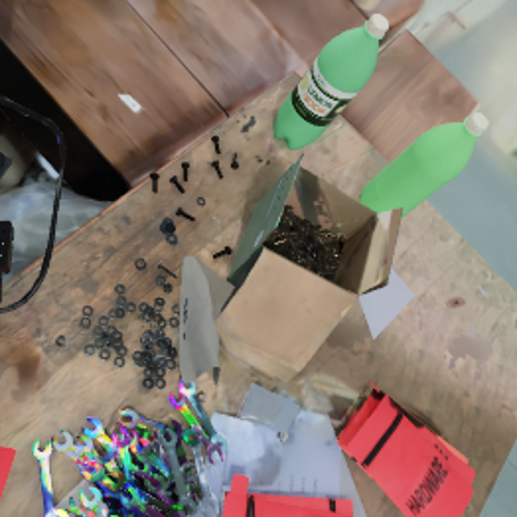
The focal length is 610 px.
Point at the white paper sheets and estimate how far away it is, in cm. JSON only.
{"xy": [304, 456], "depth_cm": 89.3}
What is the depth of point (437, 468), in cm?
91.1
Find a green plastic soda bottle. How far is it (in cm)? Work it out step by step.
Location: (316, 85)
Edges: (307, 70), (348, 104)
Size in pixels = sqrt((348 - 307)^2 + (104 - 70)^2) = 53 px
Actual size: about 8.5 cm
Distance from the camera = focal length * actual size / size in pixels = 610 * 8.5 / 53 = 97.8 cm
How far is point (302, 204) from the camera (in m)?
0.989
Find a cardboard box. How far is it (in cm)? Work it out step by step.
Location: (318, 267)
Edges: (256, 366), (348, 195)
Size in pixels = sqrt((348 - 256)^2 + (366 - 195)^2) = 194 px
Actual size: about 30.2 cm
Distance from the camera = focal length * actual size / size in pixels = 610 * 30.2 / 194 = 95.0 cm
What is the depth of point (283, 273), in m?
0.859
